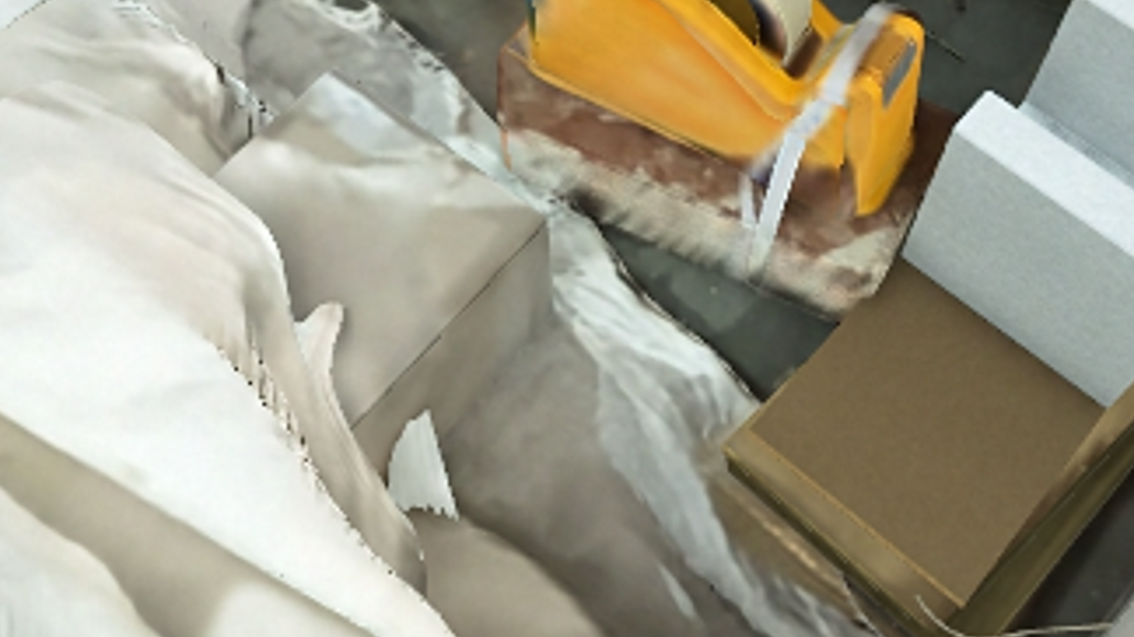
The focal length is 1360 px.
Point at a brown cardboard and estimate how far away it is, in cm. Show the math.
Pixel: (911, 425)
Opposite edges: (826, 342), (1035, 510)
Size in pixels = sqrt((1035 - 826)^2 + (510 - 342)^2) = 268 px
Real size: about 12.6 cm
Distance = focal length * real size / size in pixels = 1360 * 12.6 / 268 = 63.9 cm
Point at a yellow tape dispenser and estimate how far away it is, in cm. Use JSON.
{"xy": [687, 89], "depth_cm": 65.3}
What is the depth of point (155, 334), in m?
0.487
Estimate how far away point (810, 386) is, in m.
0.660
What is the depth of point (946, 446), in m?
0.649
